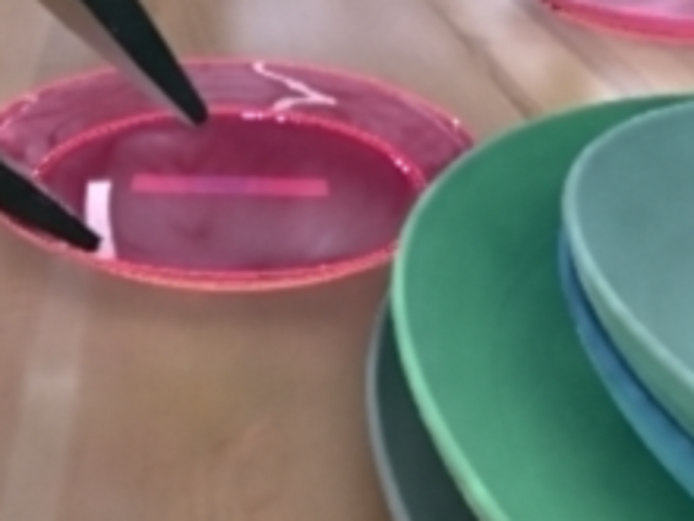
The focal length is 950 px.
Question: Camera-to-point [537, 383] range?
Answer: Around 20.0 centimeters

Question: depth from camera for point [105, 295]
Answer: Around 24.5 centimeters

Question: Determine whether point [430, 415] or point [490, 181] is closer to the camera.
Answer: Point [430, 415]

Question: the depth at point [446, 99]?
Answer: Around 38.5 centimeters

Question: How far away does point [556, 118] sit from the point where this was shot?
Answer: Around 25.8 centimeters

